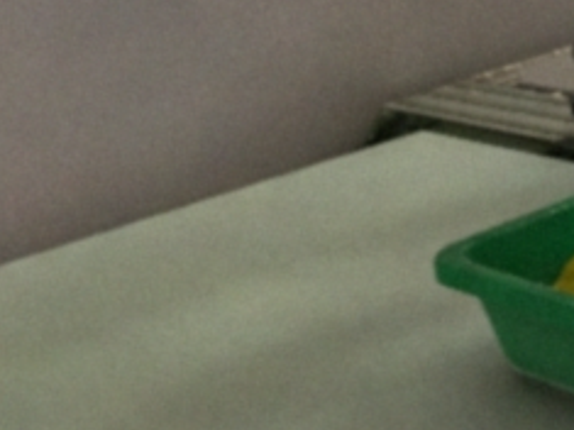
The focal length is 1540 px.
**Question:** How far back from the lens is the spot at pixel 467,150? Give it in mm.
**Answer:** 1191

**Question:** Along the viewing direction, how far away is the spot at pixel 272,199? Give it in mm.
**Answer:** 1149

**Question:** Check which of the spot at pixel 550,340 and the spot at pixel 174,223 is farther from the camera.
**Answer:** spot at pixel 174,223

